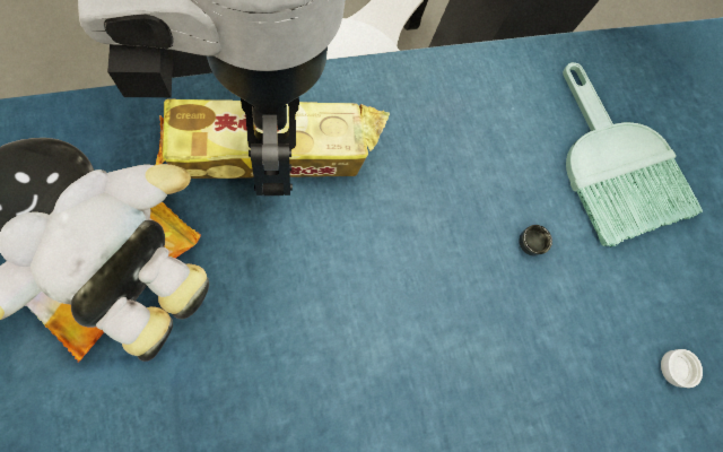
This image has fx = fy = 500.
Q1. the depth at pixel column 693, row 349 in centimetres?
A1. 45cm

Q2. depth from camera for the black cap at column 539, row 237
Use centimetres.
A2. 46cm

Q3. how far away is pixel column 223, row 122 from the camera in this shot
Use centimetres.
A3. 40cm

Q4. What's the distance from my viewpoint to pixel column 66, row 158 in centimetres?
A4. 33cm

Q5. Is pixel column 658, row 202 in front of pixel column 53, row 179, as seen from the camera? Reply YES or NO.
A5. NO

Q6. How far off is pixel column 246, row 71 from whoever took this picture in centimetres?
A6. 27cm

Q7. What's the camera's distance to pixel column 115, row 123 in centimetres?
A7. 43cm

